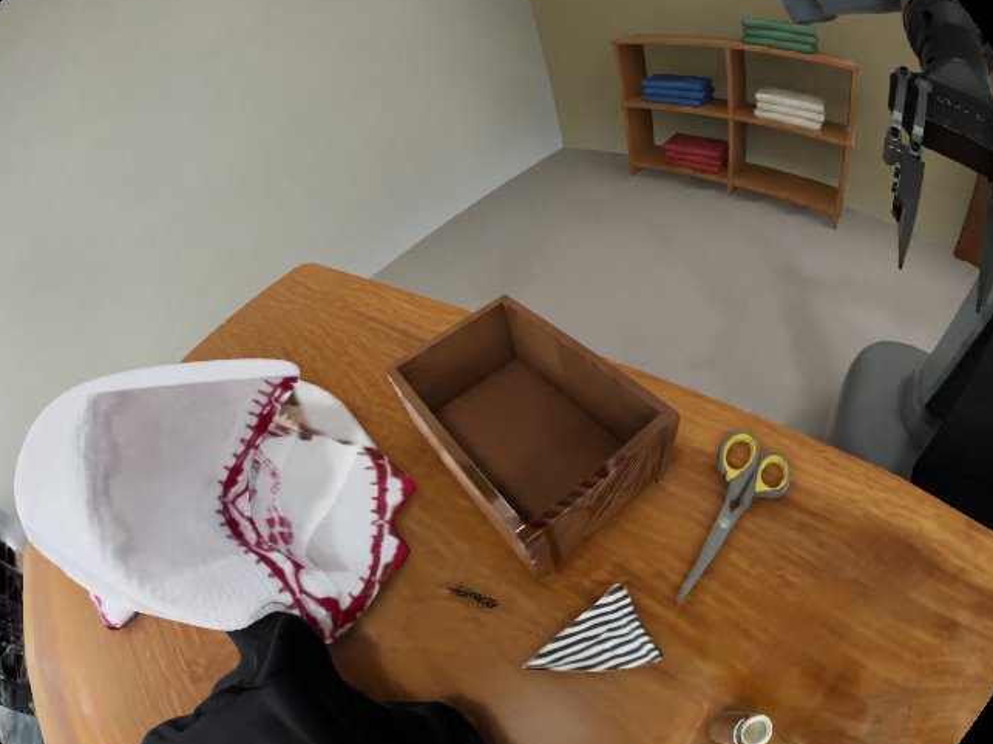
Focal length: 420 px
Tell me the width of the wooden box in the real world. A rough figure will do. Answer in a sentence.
I'd put it at 14 centimeters.
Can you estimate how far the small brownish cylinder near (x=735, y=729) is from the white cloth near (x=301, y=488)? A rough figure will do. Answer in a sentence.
That's roughly 40 centimeters.
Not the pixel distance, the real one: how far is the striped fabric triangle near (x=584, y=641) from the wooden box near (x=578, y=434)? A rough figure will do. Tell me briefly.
About 17 centimeters apart.
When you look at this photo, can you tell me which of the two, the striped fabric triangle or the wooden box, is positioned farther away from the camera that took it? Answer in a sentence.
The wooden box, it's more distant.
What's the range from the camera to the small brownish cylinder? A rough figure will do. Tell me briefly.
Roughly 13 centimeters from the viewpoint.
